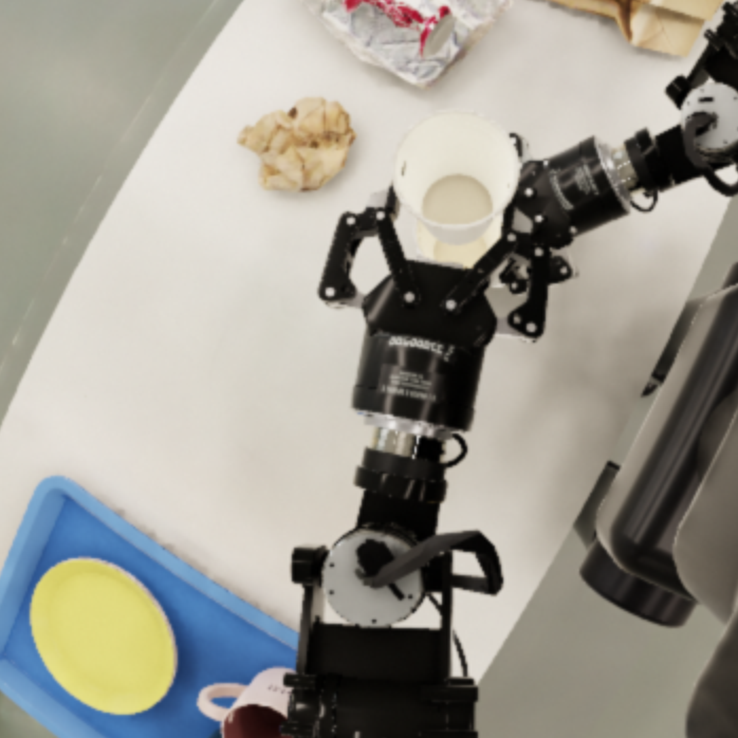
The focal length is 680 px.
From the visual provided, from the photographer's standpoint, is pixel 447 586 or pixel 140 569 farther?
pixel 140 569

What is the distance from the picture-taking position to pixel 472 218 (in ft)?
1.61

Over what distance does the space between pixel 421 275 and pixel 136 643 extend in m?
0.54

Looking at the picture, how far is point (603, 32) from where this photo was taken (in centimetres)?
65.0

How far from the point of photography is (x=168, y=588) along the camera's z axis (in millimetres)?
700

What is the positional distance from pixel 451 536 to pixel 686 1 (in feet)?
2.05

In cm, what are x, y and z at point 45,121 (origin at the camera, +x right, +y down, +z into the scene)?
(-87.2, -60.9, 157.3)

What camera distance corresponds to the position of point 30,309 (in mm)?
1557

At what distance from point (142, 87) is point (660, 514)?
154.3 cm

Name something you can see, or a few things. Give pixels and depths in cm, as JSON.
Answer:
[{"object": "crumpled brown paper", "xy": [318, 146], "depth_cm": 64.6}, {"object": "white paper cup", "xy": [451, 161], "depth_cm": 47.3}, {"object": "yellow-green plate", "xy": [89, 635], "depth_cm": 69.8}]

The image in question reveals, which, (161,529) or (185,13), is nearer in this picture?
(161,529)

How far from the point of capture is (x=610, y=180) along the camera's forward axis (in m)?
0.50

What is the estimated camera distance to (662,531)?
0.48m

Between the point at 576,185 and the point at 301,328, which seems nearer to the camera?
the point at 576,185

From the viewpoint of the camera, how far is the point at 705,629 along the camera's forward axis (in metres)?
1.32

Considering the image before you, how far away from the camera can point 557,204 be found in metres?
0.55

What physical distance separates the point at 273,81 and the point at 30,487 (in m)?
0.54

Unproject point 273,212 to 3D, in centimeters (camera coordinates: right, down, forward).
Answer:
(-10.1, -16.1, 69.5)
